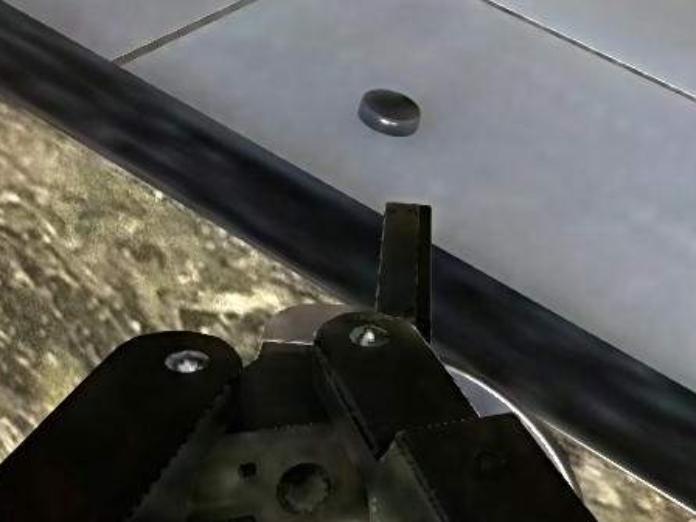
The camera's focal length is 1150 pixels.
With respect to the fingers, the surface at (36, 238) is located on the left.
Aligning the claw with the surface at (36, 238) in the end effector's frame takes 5.6 in left and 2.7 in down.
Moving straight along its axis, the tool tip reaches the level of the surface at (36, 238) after 6.2 in.
